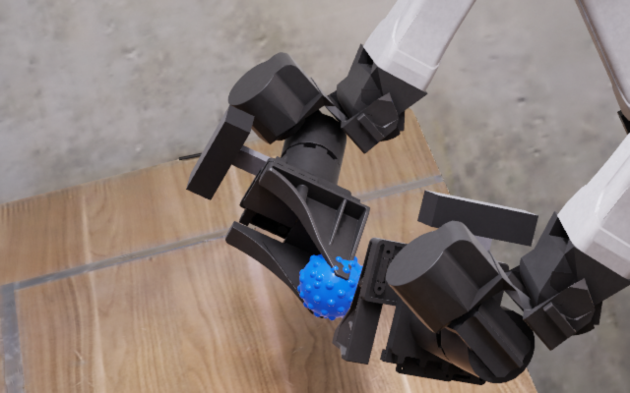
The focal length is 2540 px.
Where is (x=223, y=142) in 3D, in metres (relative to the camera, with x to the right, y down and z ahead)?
(-0.082, -0.048, 2.280)

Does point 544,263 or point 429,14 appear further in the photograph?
point 429,14

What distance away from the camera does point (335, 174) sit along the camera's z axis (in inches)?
91.35

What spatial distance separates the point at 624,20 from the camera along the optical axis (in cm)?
235.6

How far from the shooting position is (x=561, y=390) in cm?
311.3

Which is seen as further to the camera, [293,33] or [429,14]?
[293,33]

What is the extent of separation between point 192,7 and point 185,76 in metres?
0.08

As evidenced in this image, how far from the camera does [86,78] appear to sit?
9.476 feet

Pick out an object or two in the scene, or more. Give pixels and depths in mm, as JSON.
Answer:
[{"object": "blue spiky ball", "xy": [330, 296], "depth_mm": 2217}]

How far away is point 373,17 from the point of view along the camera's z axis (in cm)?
289.4

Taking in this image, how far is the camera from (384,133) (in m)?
2.33

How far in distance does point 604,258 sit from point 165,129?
1.12m

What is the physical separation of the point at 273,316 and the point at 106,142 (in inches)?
18.78

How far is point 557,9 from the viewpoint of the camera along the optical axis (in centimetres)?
291.3

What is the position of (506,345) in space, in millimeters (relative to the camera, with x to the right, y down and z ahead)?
(144, 112, 1902)

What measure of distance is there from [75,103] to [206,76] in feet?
0.50

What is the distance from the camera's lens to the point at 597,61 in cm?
294.4

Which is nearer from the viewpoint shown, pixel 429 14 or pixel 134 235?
pixel 429 14
